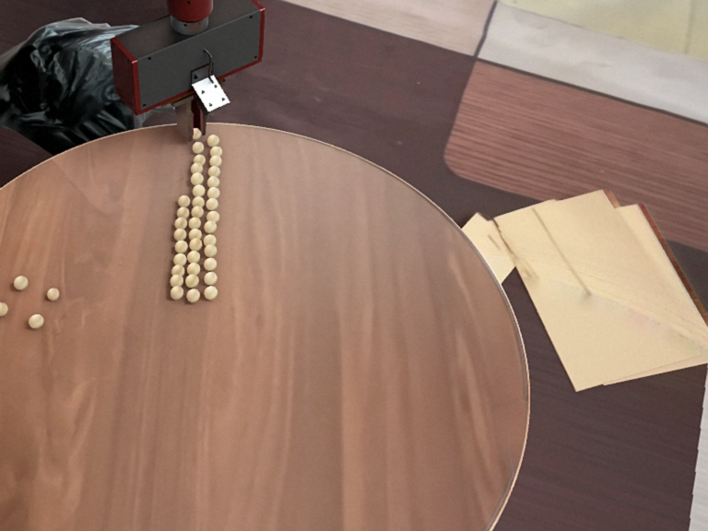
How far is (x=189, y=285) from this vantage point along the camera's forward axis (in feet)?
3.409

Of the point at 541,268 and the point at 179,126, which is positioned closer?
the point at 179,126

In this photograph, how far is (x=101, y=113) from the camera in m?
1.468

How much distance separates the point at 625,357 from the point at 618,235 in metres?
0.220

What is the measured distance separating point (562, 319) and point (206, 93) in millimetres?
636

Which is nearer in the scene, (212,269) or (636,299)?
(212,269)

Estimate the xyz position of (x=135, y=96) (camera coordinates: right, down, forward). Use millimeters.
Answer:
(-221, -171, 1033)

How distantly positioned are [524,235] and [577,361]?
22.2cm

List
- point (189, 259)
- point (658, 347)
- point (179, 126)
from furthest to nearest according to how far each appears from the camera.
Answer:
point (658, 347)
point (179, 126)
point (189, 259)

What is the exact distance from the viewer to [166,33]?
1028 mm

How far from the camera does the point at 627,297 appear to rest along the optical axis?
1.482m

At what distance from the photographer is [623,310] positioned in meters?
1.467

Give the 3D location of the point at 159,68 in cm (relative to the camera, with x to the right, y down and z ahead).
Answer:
(-19.5, -19.8, 102.8)

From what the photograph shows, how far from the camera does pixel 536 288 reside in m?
1.471

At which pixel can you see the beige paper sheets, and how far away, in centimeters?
(625, 303), 147.5 centimeters

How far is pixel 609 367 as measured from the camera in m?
1.406

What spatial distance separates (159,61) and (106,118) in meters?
0.485

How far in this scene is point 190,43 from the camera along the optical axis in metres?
1.032
